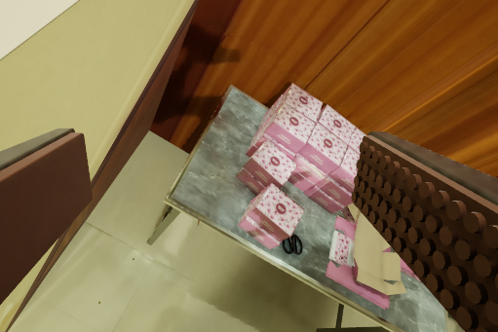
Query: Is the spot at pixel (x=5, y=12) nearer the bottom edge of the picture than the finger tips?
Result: No.
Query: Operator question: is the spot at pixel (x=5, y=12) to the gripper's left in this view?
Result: Yes.
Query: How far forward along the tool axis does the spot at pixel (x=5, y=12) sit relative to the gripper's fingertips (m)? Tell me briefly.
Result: 0.332 meters along the approach axis.
